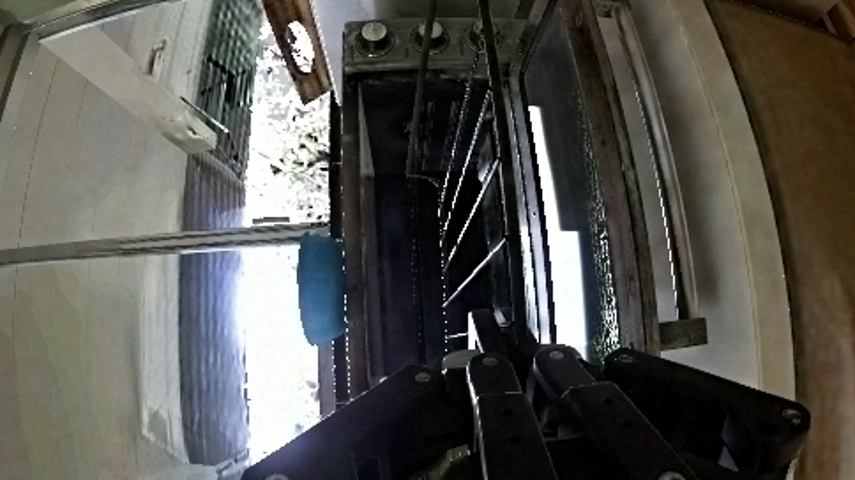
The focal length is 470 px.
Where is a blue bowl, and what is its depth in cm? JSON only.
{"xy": [331, 323], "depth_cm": 42.8}
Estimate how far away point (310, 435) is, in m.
0.091
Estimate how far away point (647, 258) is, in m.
0.243
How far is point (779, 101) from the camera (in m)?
0.250
